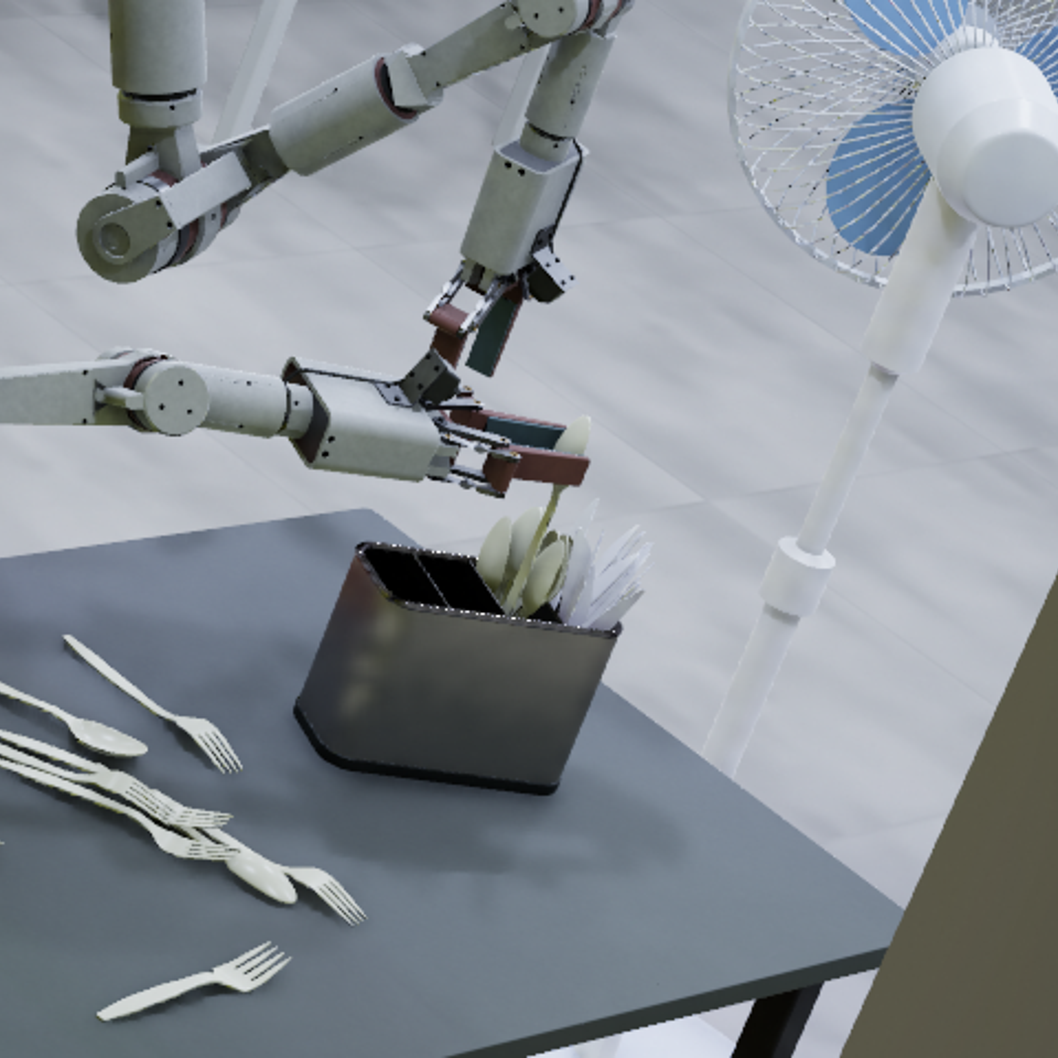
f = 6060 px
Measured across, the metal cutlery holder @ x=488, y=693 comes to 0.19m.
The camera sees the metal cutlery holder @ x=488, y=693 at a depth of 4.05m.
